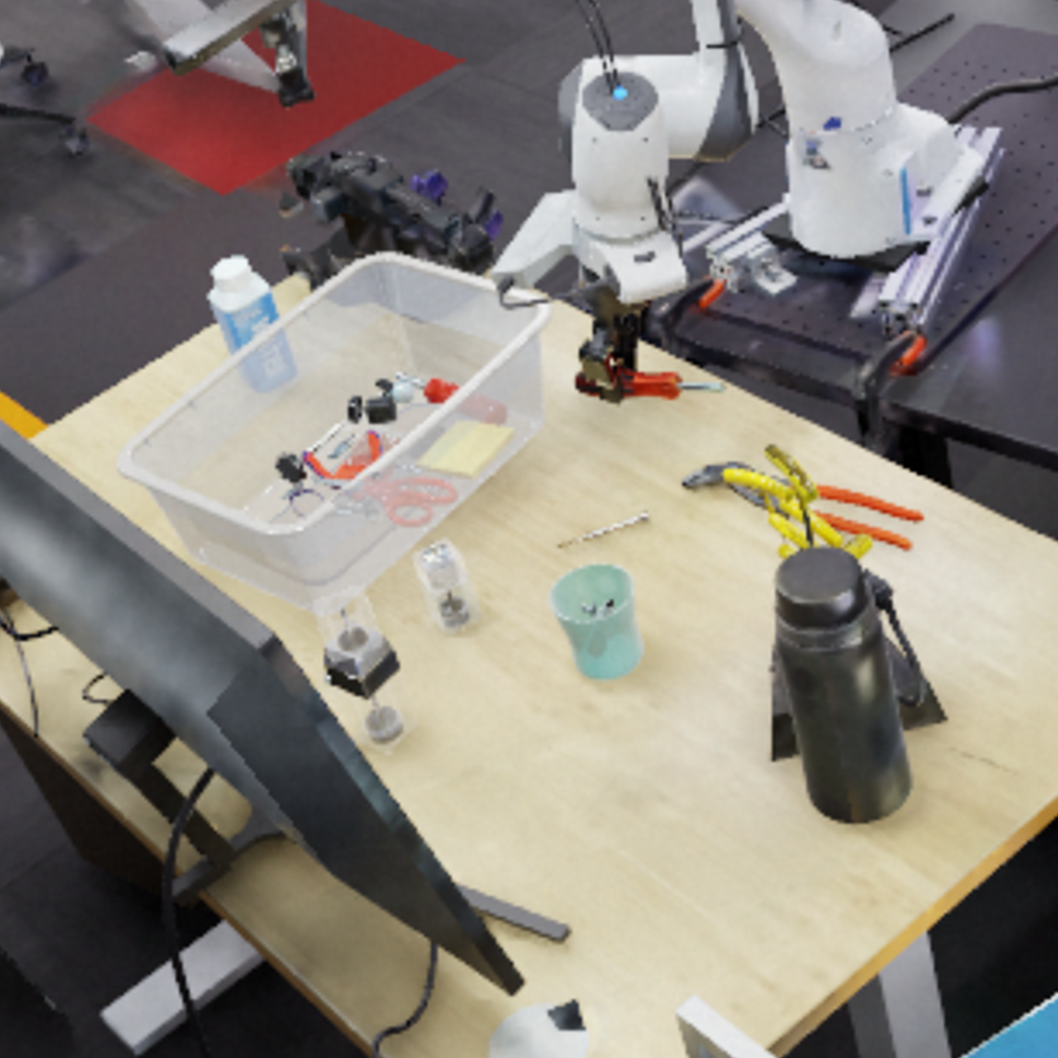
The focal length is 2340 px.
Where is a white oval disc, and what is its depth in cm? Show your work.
Pixel: (532, 1032)
Edge pixels: (489, 1051), (588, 1040)
Span in the image = sqrt((588 - 489)^2 + (1051 - 1040)^2) = 100 px
Real span ≈ 7.6 cm
Depth = focal length * real span / span in the image = 2340 * 7.6 / 100 = 177.8 cm
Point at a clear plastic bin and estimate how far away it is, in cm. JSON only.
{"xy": [270, 539], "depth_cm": 216.4}
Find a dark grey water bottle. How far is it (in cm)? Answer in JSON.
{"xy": [835, 670], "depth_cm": 176.3}
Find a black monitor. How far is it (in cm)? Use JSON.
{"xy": [284, 763], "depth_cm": 158.3}
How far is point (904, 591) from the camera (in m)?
2.065
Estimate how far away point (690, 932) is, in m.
1.816
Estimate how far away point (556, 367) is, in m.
2.472
